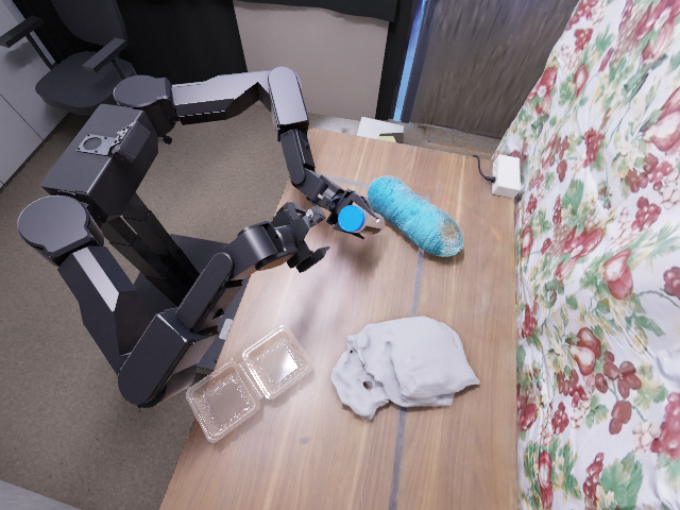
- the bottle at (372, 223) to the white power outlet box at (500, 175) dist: 527 millimetres
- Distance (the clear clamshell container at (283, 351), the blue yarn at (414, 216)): 512 millimetres
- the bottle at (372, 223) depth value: 885 millimetres
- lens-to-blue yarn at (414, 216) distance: 985 millimetres
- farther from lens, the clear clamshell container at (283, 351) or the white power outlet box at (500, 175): the white power outlet box
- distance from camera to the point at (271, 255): 598 millimetres
